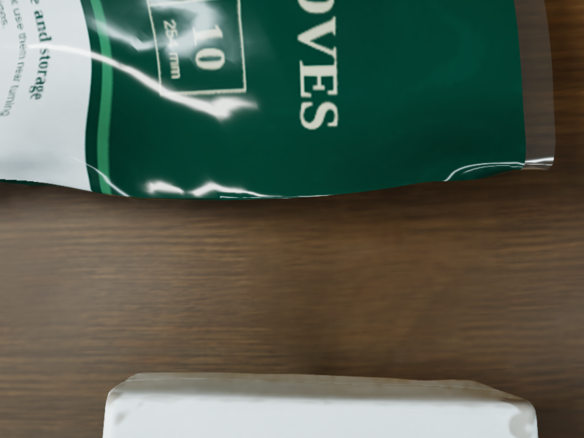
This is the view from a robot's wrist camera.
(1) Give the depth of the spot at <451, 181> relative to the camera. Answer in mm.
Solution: Roughly 148 millimeters from the viewpoint.
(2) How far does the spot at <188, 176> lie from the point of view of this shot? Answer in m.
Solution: Estimated at 0.126 meters.
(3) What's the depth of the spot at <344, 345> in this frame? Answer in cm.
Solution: That's 14.6 centimeters.
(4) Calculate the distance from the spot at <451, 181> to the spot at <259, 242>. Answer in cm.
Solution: Around 5.6 centimeters, point to point.
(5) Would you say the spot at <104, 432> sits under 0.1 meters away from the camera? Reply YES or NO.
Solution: YES
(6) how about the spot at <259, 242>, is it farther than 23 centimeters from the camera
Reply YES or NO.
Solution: NO
